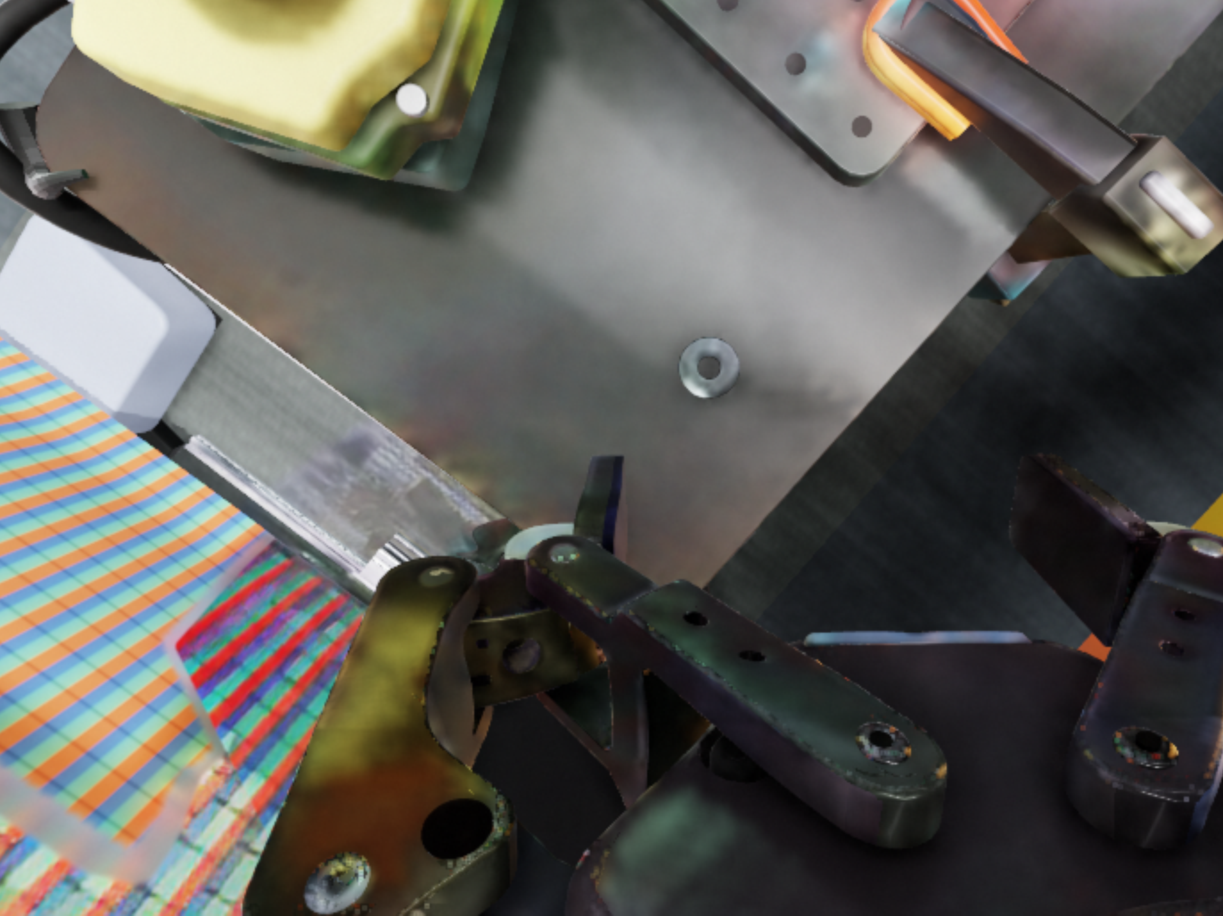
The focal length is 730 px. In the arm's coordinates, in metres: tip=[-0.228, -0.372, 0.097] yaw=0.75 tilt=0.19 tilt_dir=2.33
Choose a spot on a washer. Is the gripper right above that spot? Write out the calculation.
Washer: pixel (699, 389)
Where the gripper would land: (770, 427)
Gap right in the picture: about -0.022 m
Gap up in the picture: about 0.013 m
Picture right, in the arm's axes = (cos(yaw), sin(yaw)) = (cos(0.75), sin(0.75)) = (0.732, 0.682)
Picture up, in the arm's axes = (-sin(yaw), cos(yaw)) = (-0.682, 0.732)
Move = gap right * picture right + gap up * picture up = -0.022 * (0.732, 0.682) + 0.013 * (-0.682, 0.732) = (-0.025, -0.005) m
Goal = tip + move = (-0.228, -0.372) + (-0.025, -0.005) = (-0.253, -0.377) m
Length of the move = sqrt((-0.025)^2 + (-0.005)^2) = 0.025 m
Lined up (within 0.02 m)? 0.025 >= 0.02, so no
